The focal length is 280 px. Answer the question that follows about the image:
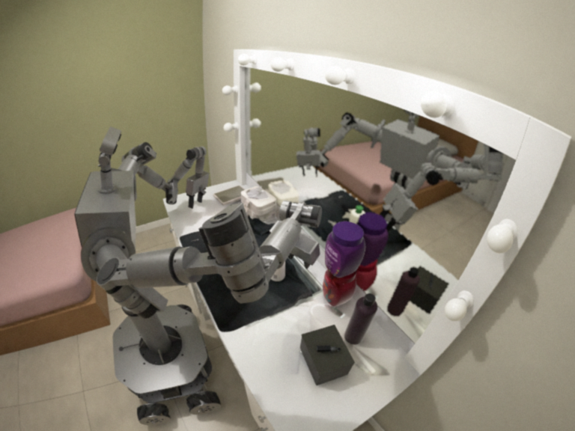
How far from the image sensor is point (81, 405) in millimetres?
1108

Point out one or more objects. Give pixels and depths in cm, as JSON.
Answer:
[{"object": "dark grey box", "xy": [324, 373], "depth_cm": 70.7}, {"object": "dark purple bottle", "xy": [354, 327], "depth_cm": 83.0}, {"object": "purple container", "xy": [347, 263], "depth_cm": 87.5}, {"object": "red container", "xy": [341, 291], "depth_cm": 94.6}]

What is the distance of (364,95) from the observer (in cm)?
70.6

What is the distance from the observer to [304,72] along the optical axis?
35.38 inches

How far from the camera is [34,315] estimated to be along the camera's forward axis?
1255mm

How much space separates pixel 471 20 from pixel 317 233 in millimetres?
942

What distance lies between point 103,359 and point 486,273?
2078mm

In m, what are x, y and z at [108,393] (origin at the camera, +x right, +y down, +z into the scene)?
(-1.100, 1.100, 1.229)

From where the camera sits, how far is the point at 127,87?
180.6 centimetres

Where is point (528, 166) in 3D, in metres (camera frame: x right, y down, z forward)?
(0.458, -0.093, 0.386)

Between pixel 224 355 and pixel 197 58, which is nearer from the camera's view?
pixel 224 355

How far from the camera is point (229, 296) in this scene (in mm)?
1039

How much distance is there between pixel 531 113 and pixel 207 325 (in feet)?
6.49

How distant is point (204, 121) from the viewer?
233.7 cm

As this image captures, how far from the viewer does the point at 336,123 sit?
34.22 inches

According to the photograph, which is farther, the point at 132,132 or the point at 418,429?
the point at 132,132

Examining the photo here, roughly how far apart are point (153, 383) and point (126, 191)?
3.204ft

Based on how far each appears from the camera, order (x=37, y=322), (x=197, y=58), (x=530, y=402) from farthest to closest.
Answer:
(x=197, y=58) > (x=37, y=322) > (x=530, y=402)
